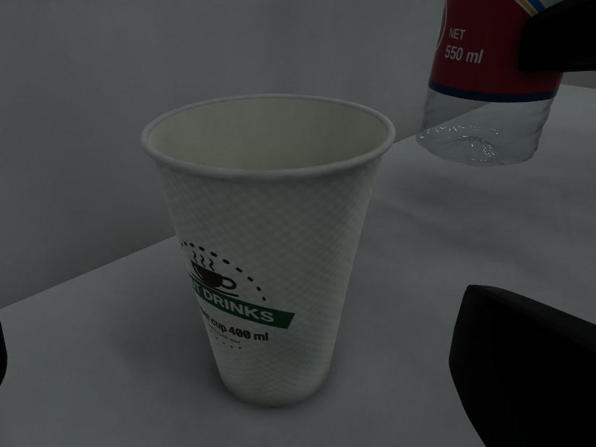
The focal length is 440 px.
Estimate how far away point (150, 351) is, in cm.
23.6
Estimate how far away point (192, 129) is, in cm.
18.2
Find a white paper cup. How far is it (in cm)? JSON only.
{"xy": [249, 269], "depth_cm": 14.7}
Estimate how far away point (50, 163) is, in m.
0.266
